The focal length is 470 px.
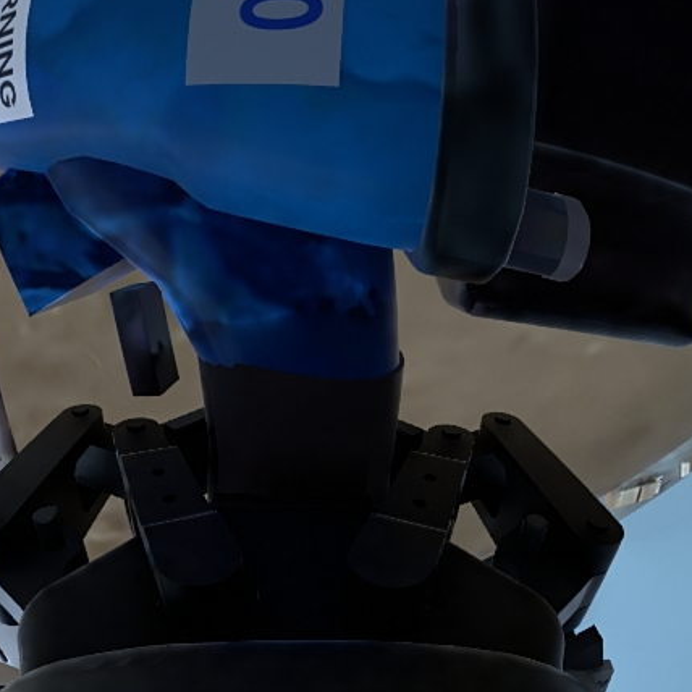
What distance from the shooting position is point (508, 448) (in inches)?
4.26

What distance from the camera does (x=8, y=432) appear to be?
0.13m

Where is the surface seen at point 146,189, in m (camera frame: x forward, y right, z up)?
(0.069, -0.032, 0.025)

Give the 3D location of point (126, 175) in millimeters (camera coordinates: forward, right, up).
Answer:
(68, -35, 28)

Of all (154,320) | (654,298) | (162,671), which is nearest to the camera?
(162,671)

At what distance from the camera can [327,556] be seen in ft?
0.23

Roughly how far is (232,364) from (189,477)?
0.02 meters

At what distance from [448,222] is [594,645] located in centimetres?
32.7

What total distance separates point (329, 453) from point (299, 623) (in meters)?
0.04

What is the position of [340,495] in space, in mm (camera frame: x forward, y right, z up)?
(90, -1, -29)

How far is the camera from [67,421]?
104 millimetres

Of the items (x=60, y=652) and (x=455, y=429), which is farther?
(x=455, y=429)

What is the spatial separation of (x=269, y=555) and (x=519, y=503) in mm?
59

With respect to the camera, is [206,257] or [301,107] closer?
[301,107]

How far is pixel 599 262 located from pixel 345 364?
47 millimetres

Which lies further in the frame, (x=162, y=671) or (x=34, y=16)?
(x=34, y=16)

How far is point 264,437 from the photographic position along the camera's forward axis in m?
0.09

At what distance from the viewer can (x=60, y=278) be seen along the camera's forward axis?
8.5cm

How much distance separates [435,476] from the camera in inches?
3.39

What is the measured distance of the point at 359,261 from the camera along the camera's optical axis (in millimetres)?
79

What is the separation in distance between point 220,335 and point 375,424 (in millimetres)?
34

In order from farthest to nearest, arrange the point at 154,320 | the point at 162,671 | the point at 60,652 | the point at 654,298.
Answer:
the point at 154,320, the point at 654,298, the point at 60,652, the point at 162,671

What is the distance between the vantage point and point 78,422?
10.4 centimetres
